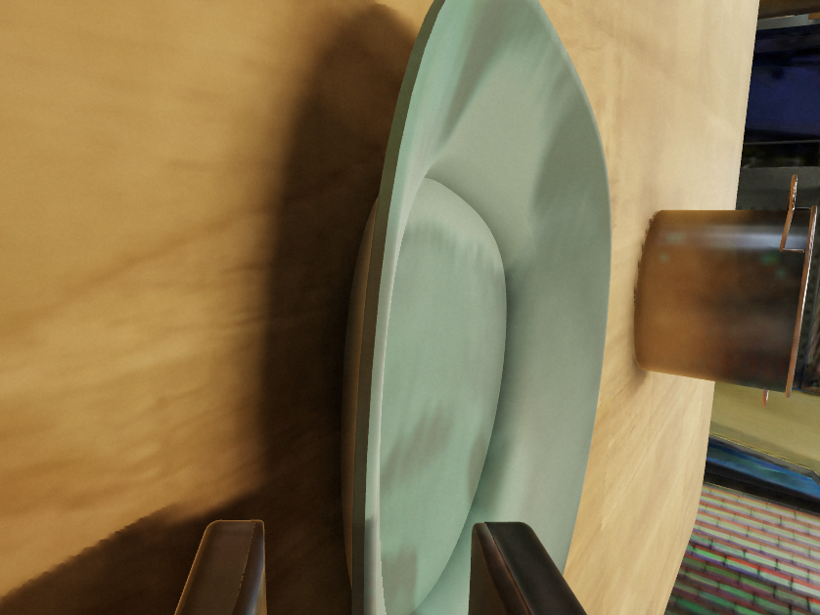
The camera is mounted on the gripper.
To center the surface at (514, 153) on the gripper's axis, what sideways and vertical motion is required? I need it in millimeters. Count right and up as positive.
35, 60

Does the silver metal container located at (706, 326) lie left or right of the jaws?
right

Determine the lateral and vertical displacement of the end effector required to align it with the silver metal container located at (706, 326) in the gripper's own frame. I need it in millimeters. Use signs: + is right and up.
178, -12

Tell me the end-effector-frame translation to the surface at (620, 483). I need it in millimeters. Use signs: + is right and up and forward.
159, -107, 245

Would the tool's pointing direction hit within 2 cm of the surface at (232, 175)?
no

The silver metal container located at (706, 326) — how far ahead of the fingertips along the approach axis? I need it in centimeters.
21.6

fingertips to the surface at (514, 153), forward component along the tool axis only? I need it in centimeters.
6.2

